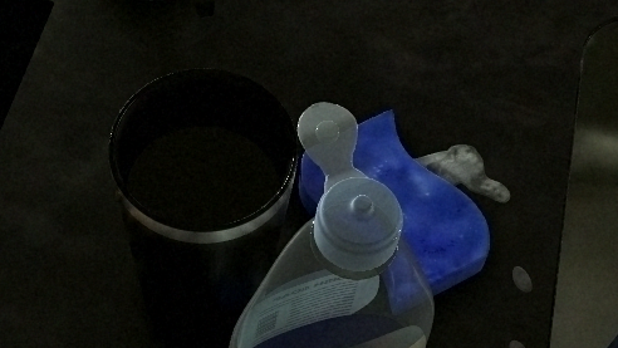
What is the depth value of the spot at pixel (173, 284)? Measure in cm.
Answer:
56.5 centimeters.
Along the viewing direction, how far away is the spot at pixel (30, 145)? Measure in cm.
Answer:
70.6 centimeters.
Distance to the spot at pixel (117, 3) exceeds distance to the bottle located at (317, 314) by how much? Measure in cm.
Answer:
30.5 centimeters.
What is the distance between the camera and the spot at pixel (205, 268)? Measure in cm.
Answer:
54.0 centimeters.
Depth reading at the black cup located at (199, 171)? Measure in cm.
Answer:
56.5 centimeters.
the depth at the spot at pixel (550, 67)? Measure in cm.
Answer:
76.4 centimeters.
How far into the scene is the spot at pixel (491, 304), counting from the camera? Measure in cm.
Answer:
67.6 centimeters.
